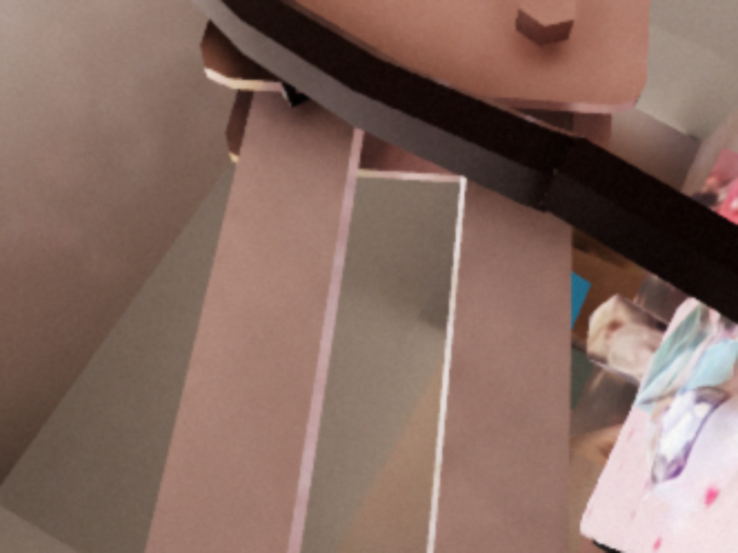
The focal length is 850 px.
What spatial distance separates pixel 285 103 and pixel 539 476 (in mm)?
36

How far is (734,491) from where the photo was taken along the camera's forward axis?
84.2 cm

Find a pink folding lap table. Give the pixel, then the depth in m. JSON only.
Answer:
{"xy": [712, 543], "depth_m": 0.839}

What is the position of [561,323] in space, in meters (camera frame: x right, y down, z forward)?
(0.015, 0.003, 0.065)

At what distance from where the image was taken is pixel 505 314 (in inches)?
2.56

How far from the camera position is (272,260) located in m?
0.067

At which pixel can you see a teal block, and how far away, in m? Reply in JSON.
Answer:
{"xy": [665, 356], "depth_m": 1.201}

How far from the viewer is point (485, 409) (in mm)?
63

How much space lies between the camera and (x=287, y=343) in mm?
65

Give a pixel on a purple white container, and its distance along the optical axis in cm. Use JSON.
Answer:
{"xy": [683, 467], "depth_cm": 87.2}

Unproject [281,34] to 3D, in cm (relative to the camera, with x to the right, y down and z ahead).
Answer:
(-0.6, -1.8, 6.0)

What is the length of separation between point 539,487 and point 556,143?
25mm

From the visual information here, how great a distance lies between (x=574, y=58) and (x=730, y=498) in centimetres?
88.0

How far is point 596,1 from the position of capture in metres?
0.073

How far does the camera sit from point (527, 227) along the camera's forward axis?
0.068 meters

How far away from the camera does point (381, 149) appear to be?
0.272ft
